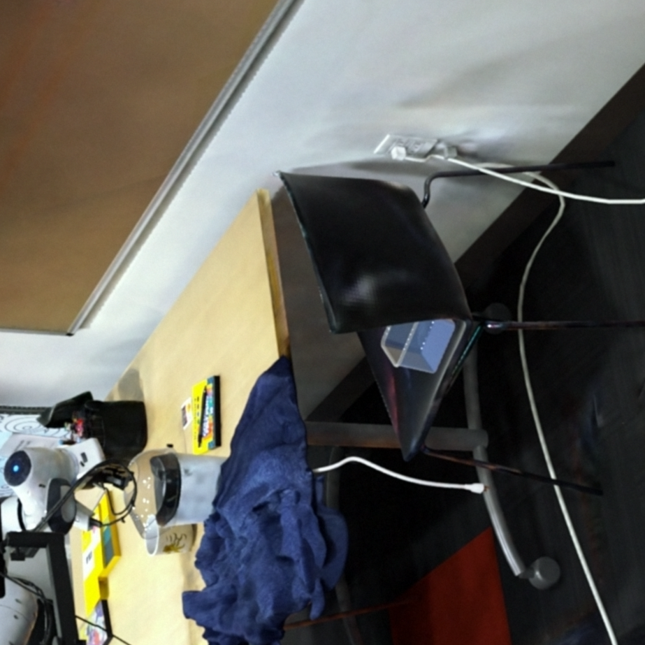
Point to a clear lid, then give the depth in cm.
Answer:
(154, 472), 380.3 cm

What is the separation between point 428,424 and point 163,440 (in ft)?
2.964

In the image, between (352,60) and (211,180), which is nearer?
(352,60)

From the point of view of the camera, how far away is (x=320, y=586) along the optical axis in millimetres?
3644

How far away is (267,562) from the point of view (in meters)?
3.722

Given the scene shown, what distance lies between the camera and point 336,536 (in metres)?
3.699

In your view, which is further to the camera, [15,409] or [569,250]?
[15,409]

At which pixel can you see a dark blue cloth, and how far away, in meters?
(247, 569), 3.759 meters

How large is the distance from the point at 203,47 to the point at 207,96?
172 mm

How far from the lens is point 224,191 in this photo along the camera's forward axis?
411.3cm

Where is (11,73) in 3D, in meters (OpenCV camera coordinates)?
(-0.594, -0.475, 3.575)

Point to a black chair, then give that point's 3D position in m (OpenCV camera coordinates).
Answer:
[404,280], at (0.161, -0.082, 3.649)

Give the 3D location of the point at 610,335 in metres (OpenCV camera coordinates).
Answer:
(0.627, 0.029, 4.078)

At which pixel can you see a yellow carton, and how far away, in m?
(96, 544), 4.831 m

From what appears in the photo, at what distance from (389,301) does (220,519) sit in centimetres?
61.6

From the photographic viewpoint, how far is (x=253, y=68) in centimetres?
368.4

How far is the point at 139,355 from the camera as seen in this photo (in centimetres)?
469.5

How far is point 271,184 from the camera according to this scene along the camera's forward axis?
411.1cm

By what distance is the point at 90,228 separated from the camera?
13.657 ft

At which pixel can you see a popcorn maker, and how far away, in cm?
(205,483), 383.2 cm

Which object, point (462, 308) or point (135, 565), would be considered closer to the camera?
point (462, 308)

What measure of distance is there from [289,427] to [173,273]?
2.533 feet
